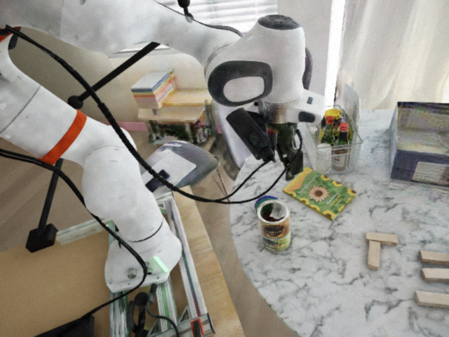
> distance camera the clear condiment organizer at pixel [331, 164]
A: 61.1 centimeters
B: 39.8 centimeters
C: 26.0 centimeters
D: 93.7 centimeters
D
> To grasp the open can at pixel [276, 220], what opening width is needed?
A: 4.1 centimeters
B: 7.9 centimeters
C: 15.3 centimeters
B
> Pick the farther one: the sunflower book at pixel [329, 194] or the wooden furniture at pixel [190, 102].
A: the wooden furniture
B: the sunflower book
A
